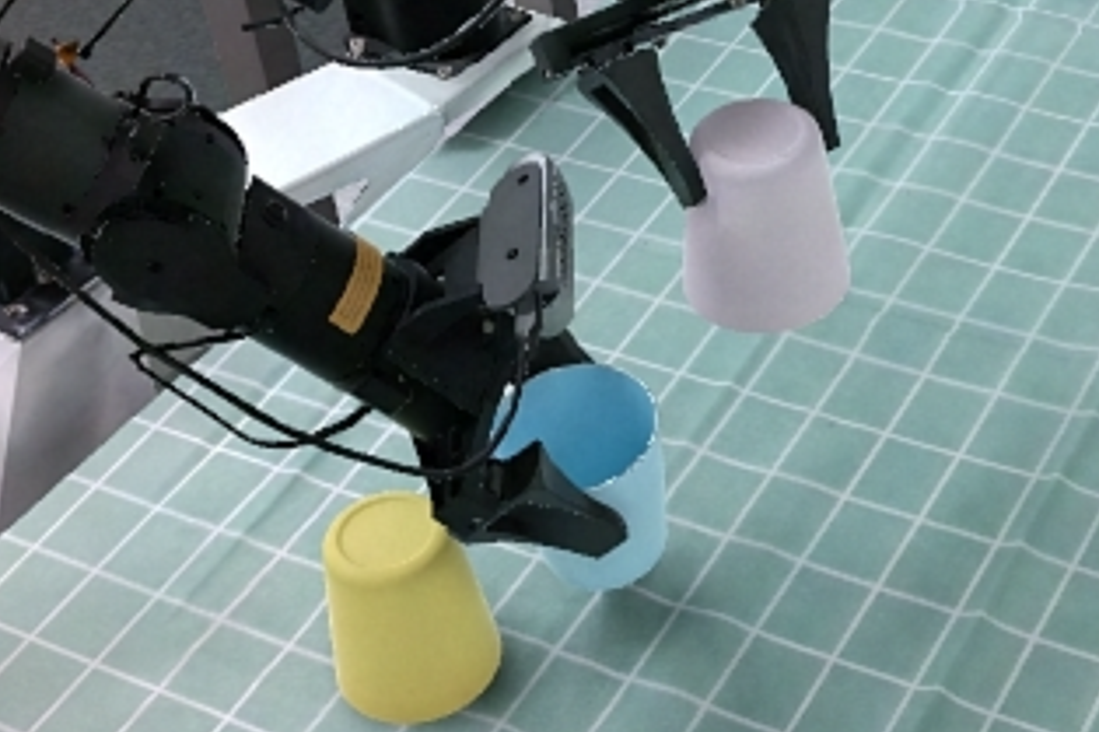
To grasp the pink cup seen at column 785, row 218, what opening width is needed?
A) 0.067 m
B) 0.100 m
A

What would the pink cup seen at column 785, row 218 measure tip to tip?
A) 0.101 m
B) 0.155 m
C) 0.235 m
A

